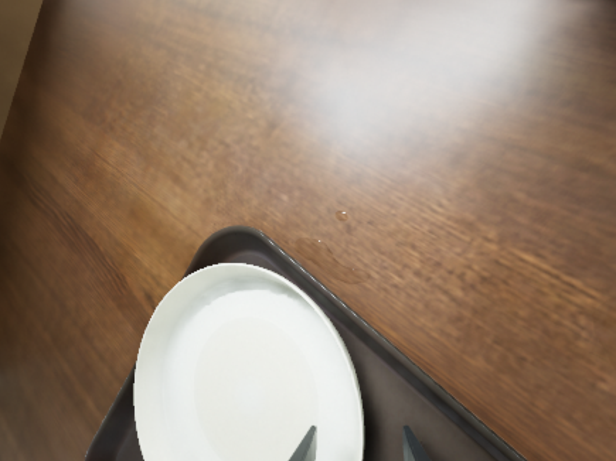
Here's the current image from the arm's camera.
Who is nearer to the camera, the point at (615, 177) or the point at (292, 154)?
the point at (615, 177)

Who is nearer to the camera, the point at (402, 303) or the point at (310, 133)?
the point at (402, 303)

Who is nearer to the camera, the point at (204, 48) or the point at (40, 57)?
the point at (204, 48)

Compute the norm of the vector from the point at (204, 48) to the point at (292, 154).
about 0.140 m

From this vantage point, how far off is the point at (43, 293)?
about 0.373 m

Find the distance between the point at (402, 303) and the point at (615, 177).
about 0.118 m

